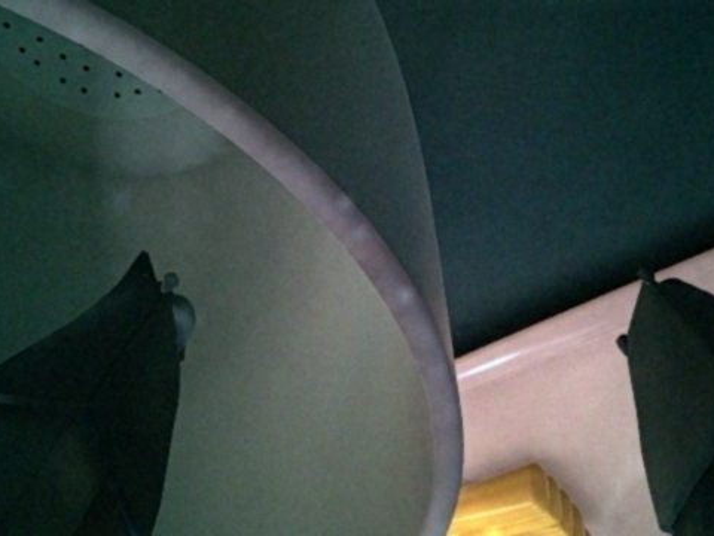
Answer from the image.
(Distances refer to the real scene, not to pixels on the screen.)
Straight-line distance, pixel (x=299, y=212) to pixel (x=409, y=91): 3.5 cm.
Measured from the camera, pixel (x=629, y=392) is 25.1 cm away.
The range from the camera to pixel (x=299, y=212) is 18.3 cm.
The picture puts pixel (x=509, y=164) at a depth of 20.6 cm.
